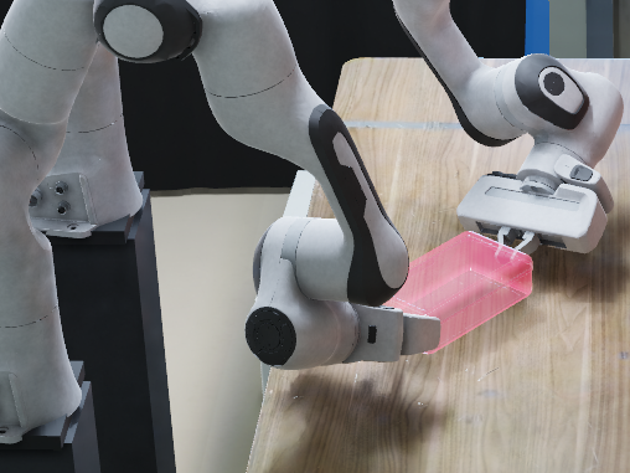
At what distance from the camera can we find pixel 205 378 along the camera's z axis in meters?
5.374

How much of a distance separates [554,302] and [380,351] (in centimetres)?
37.1

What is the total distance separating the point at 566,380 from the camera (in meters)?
3.690

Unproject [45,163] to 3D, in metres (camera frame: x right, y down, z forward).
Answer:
(-0.319, -0.086, 3.527)

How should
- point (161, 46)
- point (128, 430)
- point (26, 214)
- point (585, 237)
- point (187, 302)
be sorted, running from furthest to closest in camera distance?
point (187, 302), point (128, 430), point (585, 237), point (26, 214), point (161, 46)

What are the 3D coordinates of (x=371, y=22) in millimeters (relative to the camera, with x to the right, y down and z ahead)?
(108, -410, 5740)

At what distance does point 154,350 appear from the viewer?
4.226m

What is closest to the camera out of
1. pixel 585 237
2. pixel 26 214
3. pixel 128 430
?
pixel 26 214

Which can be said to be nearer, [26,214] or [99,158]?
[26,214]

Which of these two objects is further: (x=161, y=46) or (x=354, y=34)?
(x=354, y=34)

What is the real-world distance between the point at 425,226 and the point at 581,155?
0.857 feet

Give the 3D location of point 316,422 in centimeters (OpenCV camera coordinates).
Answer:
(0.2, 22.7, 363.8)

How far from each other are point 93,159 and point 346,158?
70.5 centimetres

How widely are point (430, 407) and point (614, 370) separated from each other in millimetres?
239

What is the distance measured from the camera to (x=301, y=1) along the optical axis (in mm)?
5715

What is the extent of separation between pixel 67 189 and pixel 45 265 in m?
0.480

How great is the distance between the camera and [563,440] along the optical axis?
3.576 m

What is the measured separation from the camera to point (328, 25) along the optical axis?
18.772 feet

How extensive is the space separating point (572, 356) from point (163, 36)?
2.522ft

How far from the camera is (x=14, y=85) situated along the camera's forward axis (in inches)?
133.76

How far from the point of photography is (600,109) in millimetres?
3932

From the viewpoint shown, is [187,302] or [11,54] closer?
[11,54]

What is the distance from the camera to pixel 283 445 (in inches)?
141.73
